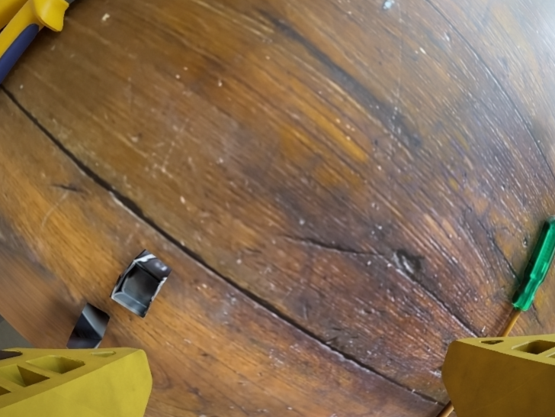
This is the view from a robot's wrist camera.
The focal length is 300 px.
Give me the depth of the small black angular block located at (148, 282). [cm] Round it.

Approximately 13 cm.

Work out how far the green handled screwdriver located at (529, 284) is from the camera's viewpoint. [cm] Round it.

Approximately 15 cm.

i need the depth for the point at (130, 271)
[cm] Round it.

Approximately 13 cm.

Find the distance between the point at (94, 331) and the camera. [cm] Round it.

Approximately 12 cm.

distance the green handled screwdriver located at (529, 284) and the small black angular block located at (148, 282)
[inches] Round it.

Approximately 10 in.

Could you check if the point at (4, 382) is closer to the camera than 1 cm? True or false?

False.

